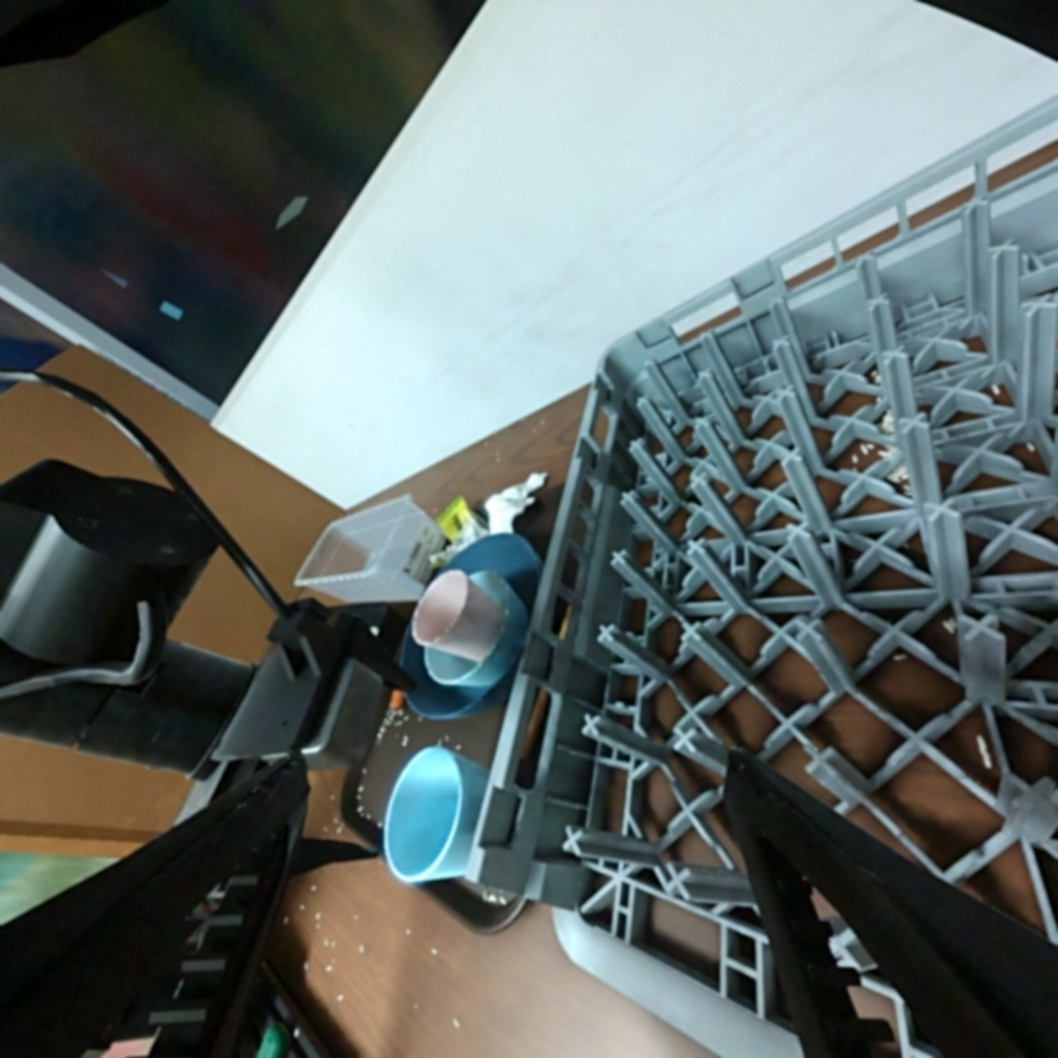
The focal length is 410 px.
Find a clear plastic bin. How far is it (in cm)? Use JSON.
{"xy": [380, 562], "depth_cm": 54.4}
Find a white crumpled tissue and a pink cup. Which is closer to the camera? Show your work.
White crumpled tissue: pixel (497, 509), depth ≈ 52.4 cm
Pink cup: pixel (460, 627), depth ≈ 37.0 cm
Compare the depths: 37.0 < 52.4
Answer: pink cup
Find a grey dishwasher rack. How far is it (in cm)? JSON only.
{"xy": [931, 260], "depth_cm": 30.9}
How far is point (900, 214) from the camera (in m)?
0.30
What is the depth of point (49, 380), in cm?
18.3
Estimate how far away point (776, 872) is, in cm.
7.5
